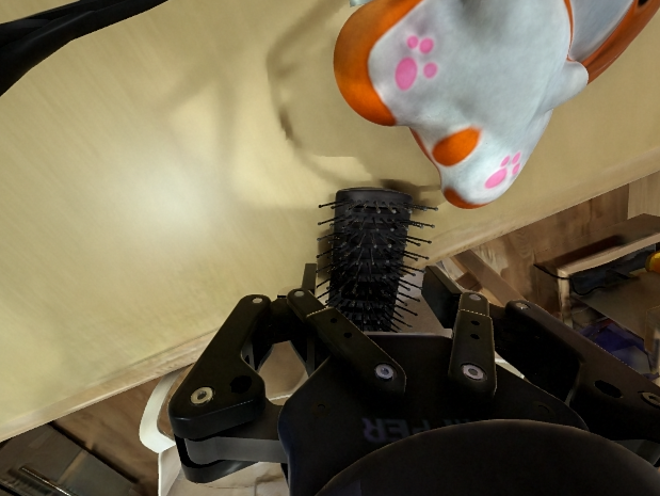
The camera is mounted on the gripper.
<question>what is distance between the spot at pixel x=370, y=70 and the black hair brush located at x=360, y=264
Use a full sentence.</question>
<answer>As the crow flies, the spot at pixel x=370, y=70 to the black hair brush located at x=360, y=264 is 3.7 inches.</answer>
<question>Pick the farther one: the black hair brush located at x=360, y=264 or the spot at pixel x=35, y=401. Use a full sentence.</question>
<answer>Between the black hair brush located at x=360, y=264 and the spot at pixel x=35, y=401, the one lying at greater depth is the spot at pixel x=35, y=401.</answer>
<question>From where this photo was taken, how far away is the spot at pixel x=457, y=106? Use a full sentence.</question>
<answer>The camera depth at the spot at pixel x=457, y=106 is 3.6 inches.</answer>
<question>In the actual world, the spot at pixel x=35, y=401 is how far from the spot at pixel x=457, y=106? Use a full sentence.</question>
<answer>A straight line from the spot at pixel x=35, y=401 to the spot at pixel x=457, y=106 would be 14.5 inches long.</answer>
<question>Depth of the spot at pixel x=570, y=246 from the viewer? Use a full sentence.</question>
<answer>Seen from the camera, the spot at pixel x=570, y=246 lies at a depth of 39.5 inches.</answer>
